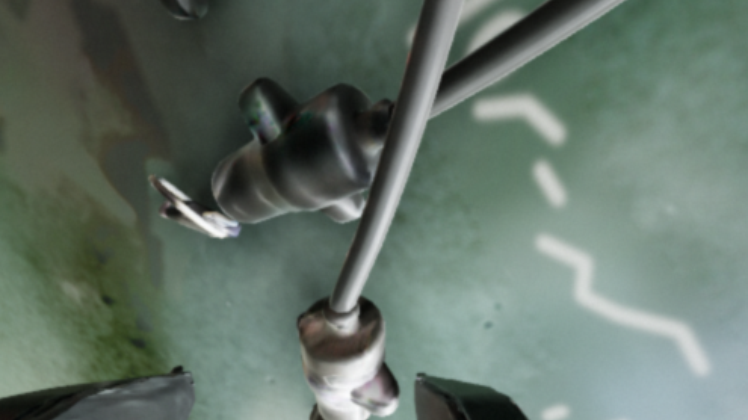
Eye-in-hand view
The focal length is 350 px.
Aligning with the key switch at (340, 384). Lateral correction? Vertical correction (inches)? Right by 0.3 inches, down by 0.4 inches
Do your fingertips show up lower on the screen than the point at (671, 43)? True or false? True
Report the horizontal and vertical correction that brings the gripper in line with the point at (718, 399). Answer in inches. Right by 4.6 inches, down by 0.8 inches
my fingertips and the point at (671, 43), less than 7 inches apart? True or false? True
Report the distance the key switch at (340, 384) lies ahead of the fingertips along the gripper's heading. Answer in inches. Approximately 0.7 inches
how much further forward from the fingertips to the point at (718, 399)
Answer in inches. Approximately 1.1 inches
